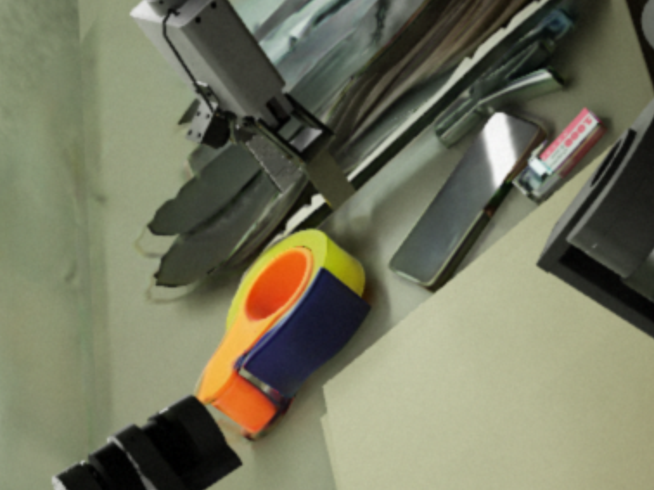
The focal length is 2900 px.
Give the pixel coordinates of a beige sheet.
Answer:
[487,257]

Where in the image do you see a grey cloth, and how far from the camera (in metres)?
(390, 19), 2.505 metres

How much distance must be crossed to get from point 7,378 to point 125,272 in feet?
0.484

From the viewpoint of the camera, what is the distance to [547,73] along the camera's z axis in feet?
7.729

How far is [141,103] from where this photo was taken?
291.2 cm

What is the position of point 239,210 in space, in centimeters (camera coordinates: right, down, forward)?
(-7.7, -3.0, 254.8)

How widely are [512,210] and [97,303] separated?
565 millimetres

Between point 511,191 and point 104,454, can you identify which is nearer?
point 104,454

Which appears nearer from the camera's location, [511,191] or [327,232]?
[511,191]

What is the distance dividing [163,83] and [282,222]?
0.428 m

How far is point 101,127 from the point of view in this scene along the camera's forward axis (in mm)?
2947

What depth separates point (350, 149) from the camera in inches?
99.27

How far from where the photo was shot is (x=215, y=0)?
216.5 centimetres

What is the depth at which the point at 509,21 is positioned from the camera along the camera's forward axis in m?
2.442

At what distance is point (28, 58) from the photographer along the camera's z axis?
3.186 meters

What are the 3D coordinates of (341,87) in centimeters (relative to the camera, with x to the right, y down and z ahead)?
(1.3, -13.6, 250.1)

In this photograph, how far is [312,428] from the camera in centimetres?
235.0

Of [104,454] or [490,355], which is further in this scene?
[490,355]

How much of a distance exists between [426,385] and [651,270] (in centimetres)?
104.5

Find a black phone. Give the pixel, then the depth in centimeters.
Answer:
(457, 234), 233.1 centimeters
